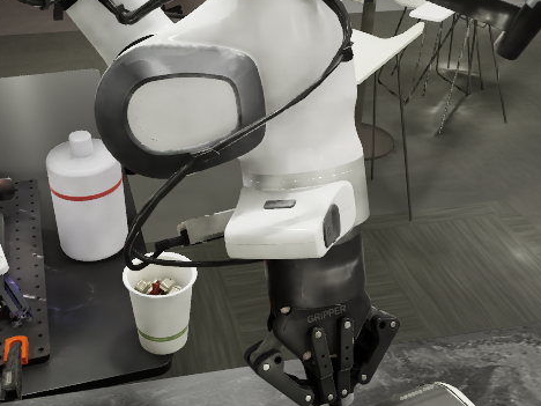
Query: In this picture, how far from the camera is the white container near (83, 211)?
Result: about 926 mm
Query: Based on this photo, what's the distance between the white container near (83, 211) and the spot at (136, 137)?
Result: about 559 mm
Query: depth of the spot at (45, 177)
Result: about 1181 mm
Query: what depth is the spot at (449, 302) at
Result: about 2267 mm
Query: Straight-line distance, the spot at (45, 177) to the spot at (512, 300)?
Result: about 1728 mm
Query: How far does the spot at (187, 21) lie from the point of view of this shot?
Result: about 415 mm
Query: For this image, determine the depth of the spot at (42, 260).
Result: about 950 mm
Query: the depth at the spot at (136, 137)?
Result: about 403 mm
